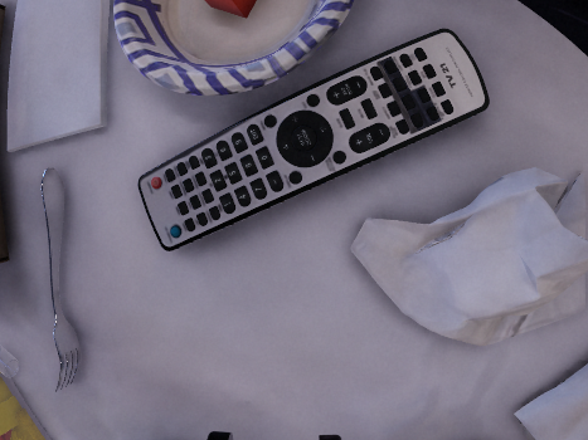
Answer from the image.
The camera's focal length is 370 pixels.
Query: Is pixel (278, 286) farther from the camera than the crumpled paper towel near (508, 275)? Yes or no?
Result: yes
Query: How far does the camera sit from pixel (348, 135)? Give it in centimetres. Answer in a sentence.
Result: The camera is separated from pixel (348, 135) by 18.3 centimetres.
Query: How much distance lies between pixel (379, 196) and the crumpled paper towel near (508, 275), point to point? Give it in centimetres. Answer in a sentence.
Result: Pixel (379, 196) and the crumpled paper towel near (508, 275) are 8.3 centimetres apart.
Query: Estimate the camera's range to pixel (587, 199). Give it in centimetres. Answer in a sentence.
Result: In this image, the depth of pixel (587, 199) is roughly 17.8 centimetres.
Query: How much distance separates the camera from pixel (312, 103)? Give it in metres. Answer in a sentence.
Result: Pixel (312, 103) lies at roughly 0.183 metres from the camera.
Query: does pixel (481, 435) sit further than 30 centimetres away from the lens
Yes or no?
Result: no
